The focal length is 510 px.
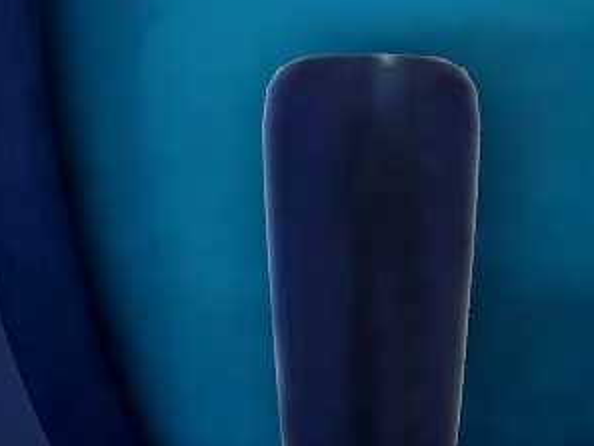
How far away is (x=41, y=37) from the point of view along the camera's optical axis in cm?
9.9

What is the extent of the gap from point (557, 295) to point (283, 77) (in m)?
0.077

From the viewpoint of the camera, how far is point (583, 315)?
102 millimetres

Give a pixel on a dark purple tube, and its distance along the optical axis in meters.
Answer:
(359,389), 0.067 meters

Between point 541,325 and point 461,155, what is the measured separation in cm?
6.3

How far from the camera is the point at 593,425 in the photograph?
4.29 inches

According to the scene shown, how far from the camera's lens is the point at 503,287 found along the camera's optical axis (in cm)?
10.2

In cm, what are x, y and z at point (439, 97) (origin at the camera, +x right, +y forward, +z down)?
(1.7, 5.9, -1.5)

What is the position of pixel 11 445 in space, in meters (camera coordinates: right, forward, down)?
(-0.062, 0.092, 0.047)

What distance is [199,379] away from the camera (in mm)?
118

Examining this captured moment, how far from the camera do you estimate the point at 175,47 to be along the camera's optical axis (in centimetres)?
9.9

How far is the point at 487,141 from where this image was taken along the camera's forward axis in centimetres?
9.5

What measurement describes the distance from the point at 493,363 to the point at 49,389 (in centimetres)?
9.6

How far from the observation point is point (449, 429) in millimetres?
71

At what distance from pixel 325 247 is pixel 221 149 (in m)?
0.047
